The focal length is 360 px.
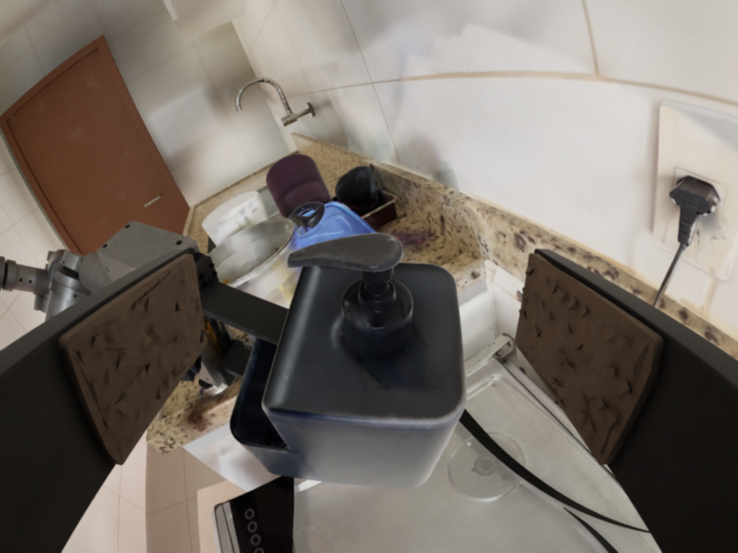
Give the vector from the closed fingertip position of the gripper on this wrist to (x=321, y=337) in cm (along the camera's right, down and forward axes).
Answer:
(-1.9, 2.2, 7.6)

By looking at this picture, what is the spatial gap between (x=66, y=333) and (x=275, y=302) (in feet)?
1.441

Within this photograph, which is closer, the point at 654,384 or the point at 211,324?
the point at 654,384

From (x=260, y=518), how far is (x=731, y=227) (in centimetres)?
58.5

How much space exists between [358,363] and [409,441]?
4.0cm

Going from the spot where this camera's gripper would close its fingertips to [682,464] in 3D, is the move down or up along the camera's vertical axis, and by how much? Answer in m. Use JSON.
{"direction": "down", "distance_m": 0.019}

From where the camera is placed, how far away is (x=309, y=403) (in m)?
0.134

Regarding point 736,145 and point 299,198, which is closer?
point 736,145

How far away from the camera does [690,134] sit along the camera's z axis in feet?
0.524

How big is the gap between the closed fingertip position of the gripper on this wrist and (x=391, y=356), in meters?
0.074

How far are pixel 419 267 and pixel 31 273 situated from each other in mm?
726

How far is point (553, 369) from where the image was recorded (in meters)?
0.065

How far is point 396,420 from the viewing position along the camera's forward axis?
12.9 centimetres

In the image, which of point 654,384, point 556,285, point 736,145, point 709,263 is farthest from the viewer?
point 709,263

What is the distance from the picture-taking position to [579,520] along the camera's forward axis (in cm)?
25.9

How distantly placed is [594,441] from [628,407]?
1.1 cm

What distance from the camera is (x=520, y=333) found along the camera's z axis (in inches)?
3.26

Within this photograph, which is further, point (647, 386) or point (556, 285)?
point (556, 285)

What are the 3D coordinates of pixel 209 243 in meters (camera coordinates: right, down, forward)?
(-0.534, -0.112, 1.110)

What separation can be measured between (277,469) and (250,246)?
437 mm

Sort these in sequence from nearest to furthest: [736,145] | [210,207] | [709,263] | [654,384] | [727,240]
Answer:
[654,384] → [736,145] → [727,240] → [709,263] → [210,207]

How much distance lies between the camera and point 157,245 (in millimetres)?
231

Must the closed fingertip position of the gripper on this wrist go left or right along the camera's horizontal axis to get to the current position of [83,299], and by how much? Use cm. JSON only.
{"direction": "left", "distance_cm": 4.7}

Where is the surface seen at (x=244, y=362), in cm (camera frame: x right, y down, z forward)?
(-10.8, 7.5, 29.3)

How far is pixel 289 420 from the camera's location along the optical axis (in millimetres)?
136

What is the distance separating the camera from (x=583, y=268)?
64 mm

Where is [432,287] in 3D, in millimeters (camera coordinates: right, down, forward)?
(32, 6, 179)
